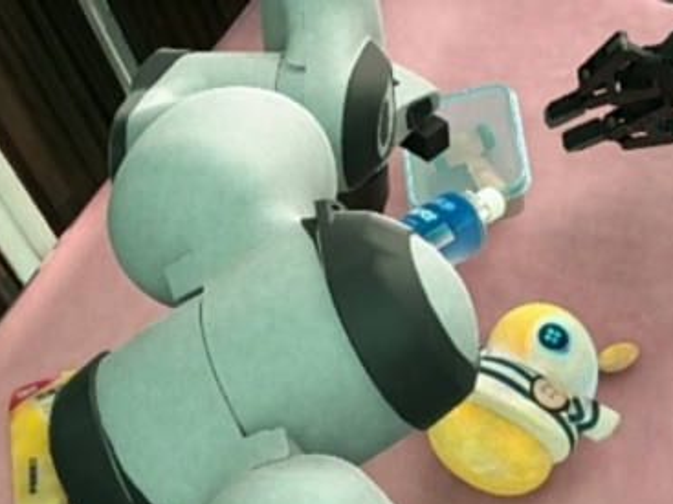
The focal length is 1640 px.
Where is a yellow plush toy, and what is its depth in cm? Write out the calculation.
Position in the image: (512, 411)
Edges: (484, 490), (583, 328)
Size in pixels = √((583 - 484)² + (490 - 328)²) = 190 px
Actual size ≈ 15.8 cm
Depth = focal length · actual size / size in pixels = 1640 · 15.8 / 190 = 136.4 cm
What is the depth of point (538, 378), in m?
1.319
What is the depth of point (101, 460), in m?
0.768
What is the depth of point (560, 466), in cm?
138.3
